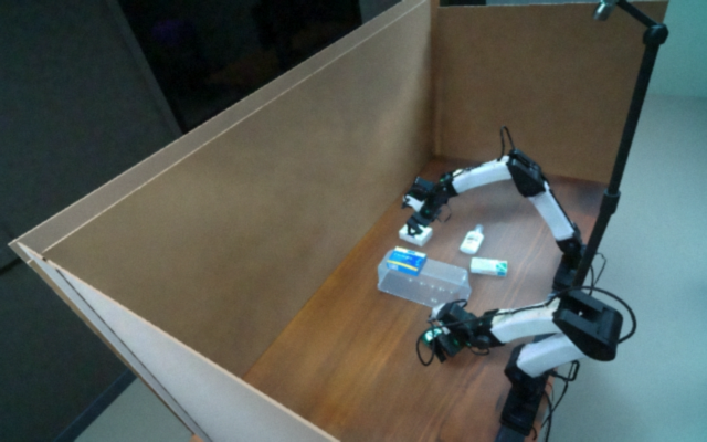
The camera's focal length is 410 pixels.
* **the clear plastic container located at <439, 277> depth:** 1.35 m.
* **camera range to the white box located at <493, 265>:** 1.44 m.
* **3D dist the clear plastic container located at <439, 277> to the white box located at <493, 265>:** 0.23 m.
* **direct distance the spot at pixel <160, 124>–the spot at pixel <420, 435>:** 1.82 m.
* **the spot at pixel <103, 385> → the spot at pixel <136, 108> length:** 1.42 m.
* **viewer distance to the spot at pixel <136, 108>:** 1.93 m.
